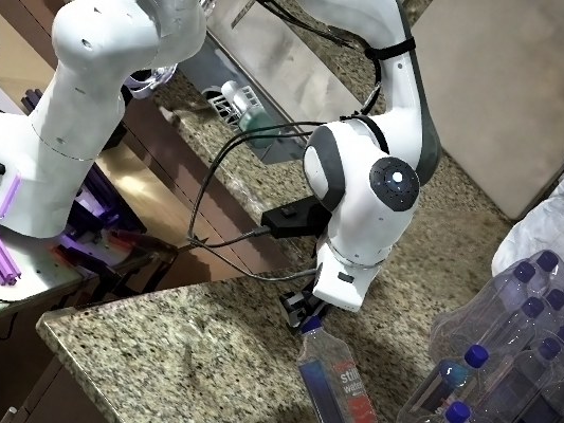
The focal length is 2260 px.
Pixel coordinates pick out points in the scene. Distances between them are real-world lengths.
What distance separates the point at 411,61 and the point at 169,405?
0.56 metres

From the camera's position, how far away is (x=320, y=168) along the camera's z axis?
112.43 inches

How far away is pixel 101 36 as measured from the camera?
2.96 m

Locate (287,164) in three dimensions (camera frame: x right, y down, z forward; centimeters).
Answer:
(0.8, -7.5, 360.4)

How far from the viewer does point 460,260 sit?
3662mm

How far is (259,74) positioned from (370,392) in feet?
3.11

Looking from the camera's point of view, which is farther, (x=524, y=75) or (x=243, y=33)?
(x=243, y=33)

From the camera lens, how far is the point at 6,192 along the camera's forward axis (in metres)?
3.16

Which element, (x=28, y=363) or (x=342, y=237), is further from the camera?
(x=28, y=363)

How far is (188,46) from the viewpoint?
3.10 meters

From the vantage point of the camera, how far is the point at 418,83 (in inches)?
114.44

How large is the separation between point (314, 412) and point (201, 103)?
66.7cm

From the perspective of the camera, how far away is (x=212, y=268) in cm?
357.7

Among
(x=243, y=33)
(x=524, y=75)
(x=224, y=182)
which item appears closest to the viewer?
(x=224, y=182)

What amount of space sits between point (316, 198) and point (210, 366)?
0.30m

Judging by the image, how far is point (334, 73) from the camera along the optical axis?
155.37 inches

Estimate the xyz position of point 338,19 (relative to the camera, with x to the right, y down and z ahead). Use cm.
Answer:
(7.1, -24.2, 284.7)
